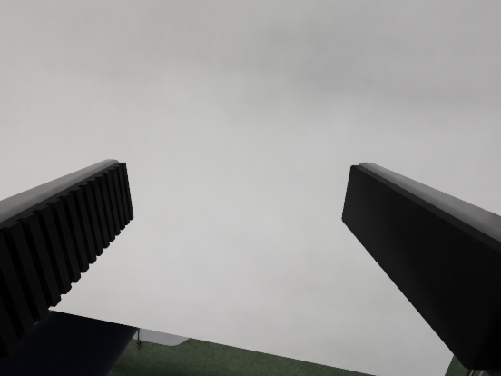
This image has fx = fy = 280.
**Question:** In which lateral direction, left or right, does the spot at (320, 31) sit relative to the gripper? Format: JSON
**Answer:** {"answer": "right"}

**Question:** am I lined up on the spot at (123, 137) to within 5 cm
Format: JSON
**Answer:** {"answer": false}

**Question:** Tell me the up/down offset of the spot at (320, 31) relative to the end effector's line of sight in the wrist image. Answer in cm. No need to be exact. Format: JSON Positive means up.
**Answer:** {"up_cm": 7}

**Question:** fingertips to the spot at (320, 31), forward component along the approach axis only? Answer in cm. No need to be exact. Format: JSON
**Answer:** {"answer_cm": 9}

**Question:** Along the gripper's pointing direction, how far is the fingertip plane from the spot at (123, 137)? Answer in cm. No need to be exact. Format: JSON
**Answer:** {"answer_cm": 9}

